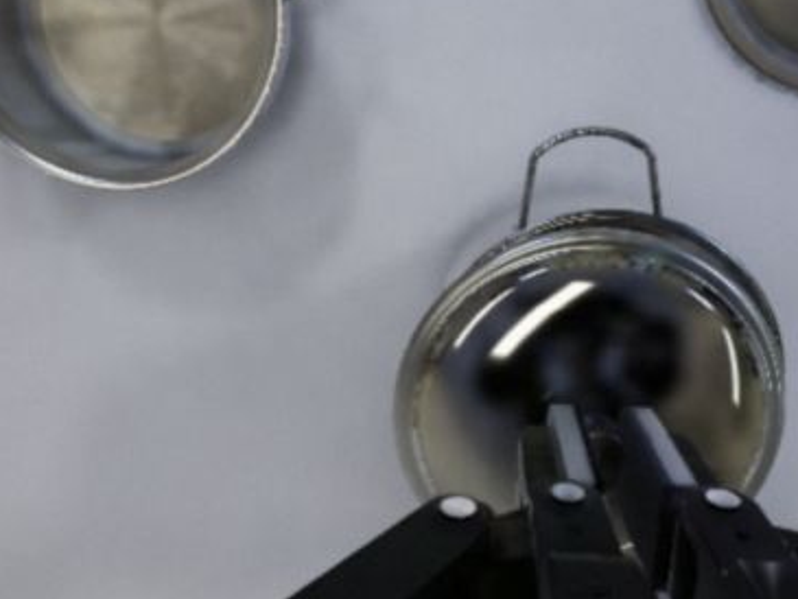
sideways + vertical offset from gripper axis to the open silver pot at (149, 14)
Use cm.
13.2 centimetres left / 10.2 centimetres up
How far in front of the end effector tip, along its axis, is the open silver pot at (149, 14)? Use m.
roughly 0.096 metres
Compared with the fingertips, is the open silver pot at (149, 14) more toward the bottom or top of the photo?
top
